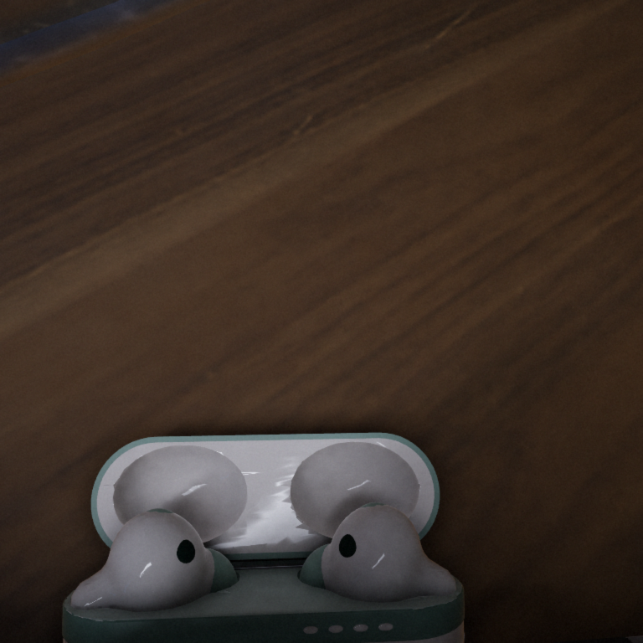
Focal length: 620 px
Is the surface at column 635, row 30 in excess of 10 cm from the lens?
yes

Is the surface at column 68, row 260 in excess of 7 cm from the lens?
yes

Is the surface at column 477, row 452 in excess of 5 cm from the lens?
yes

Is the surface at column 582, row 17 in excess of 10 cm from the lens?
yes

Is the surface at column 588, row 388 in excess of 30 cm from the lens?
no

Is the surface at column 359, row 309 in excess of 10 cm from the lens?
yes

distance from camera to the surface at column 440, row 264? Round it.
about 15 cm

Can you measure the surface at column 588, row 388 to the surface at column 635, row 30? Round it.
about 13 cm

